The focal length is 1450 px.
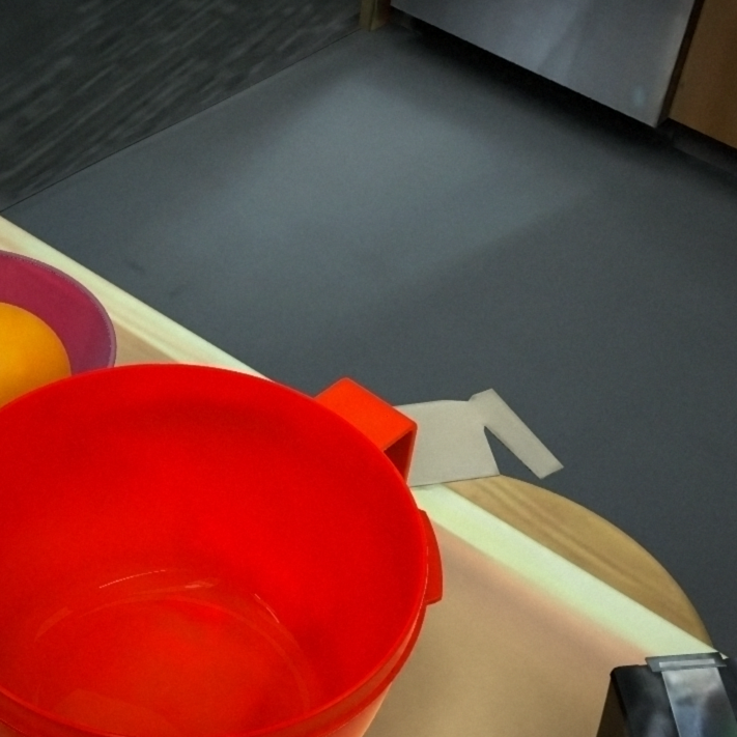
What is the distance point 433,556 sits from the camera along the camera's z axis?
1.327ft

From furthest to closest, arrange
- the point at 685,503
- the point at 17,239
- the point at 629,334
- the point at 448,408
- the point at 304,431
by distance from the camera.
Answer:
the point at 629,334, the point at 685,503, the point at 17,239, the point at 448,408, the point at 304,431

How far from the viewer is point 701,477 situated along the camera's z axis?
2064mm

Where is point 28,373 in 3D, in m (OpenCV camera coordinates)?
(-0.112, 0.002, 0.477)

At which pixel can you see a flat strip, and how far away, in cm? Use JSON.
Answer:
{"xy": [459, 448], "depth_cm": 54.7}

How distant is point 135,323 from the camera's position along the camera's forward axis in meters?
0.580

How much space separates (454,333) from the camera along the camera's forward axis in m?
2.233

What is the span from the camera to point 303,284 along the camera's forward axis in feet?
7.454

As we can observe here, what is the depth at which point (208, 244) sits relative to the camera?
2317 mm

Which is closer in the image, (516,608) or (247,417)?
(247,417)

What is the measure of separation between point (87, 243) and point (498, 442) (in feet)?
2.380

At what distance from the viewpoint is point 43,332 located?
1.602 feet

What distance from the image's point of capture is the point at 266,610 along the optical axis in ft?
1.544

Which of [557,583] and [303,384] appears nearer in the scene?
[557,583]

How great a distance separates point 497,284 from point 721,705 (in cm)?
196.8

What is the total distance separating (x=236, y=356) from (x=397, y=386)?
0.783 ft

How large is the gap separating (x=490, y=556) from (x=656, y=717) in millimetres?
127

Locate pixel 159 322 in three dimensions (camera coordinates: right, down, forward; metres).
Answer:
(-0.084, -0.018, 0.583)
